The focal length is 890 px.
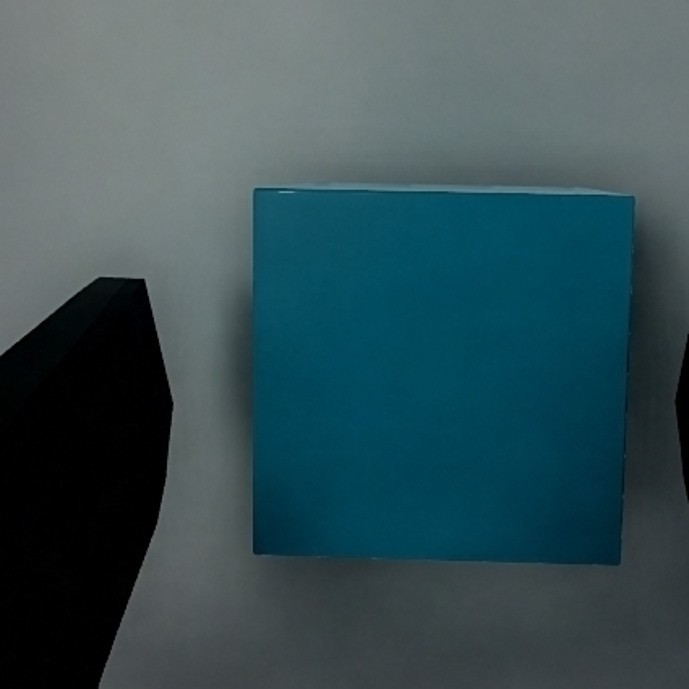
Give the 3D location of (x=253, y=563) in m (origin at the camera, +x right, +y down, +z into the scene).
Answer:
(-0.014, 0.034, 0.145)

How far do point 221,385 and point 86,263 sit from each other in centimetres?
2.7

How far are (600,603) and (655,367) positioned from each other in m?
0.038

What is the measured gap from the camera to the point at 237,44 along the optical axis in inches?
5.09

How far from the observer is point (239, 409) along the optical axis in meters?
0.140

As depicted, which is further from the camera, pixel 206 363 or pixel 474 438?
pixel 206 363

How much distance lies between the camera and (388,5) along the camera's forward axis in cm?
12.5

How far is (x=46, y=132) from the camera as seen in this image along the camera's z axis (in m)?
0.136

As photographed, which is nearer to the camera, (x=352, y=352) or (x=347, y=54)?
(x=352, y=352)

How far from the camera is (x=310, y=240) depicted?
3.67 inches

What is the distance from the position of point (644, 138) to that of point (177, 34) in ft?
0.232

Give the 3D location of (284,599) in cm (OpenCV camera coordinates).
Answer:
(-0.9, 3.9, 14.5)

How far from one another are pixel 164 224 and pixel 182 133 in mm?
14

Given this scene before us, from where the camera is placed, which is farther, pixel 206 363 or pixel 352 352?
pixel 206 363

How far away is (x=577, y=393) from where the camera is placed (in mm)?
93

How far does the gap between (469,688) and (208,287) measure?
75mm

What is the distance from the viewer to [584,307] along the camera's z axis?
0.299 feet

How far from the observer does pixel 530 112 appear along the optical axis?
4.95 inches

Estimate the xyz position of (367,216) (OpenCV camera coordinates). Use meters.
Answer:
(0.002, -0.013, 0.092)

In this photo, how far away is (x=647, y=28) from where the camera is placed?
12.1 centimetres

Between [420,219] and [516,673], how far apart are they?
8.5 centimetres
